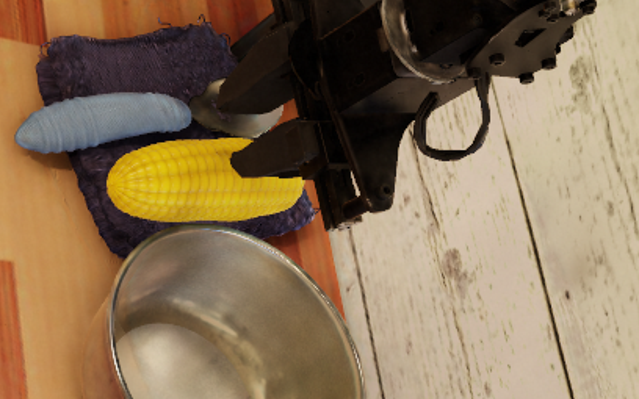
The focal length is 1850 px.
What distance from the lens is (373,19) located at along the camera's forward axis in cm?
62.6

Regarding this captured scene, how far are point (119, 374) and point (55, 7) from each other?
20.3cm

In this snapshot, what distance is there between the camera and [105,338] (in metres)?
0.688

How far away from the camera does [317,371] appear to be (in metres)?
0.760

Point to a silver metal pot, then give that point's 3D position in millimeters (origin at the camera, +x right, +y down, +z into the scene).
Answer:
(241, 346), at (-32, 62, 773)

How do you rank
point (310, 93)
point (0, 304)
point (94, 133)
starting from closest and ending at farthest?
point (310, 93) → point (0, 304) → point (94, 133)

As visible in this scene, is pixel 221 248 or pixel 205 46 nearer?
pixel 221 248

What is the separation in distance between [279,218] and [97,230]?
3.47 inches

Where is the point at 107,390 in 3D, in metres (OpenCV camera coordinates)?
(-0.079, 0.071, 0.686)

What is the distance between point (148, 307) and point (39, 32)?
13.2cm

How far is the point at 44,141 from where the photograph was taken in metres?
0.753

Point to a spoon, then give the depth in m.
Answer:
[90, 113], 0.763 m

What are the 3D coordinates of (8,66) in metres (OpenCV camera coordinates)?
(-0.130, -0.056, 0.774)

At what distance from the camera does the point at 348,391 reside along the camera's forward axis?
747 mm

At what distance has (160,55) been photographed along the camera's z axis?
818mm

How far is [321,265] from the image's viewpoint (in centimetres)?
82.9

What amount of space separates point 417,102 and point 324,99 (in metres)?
0.033

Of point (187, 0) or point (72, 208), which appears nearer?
point (72, 208)

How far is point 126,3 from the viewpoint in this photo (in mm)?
832
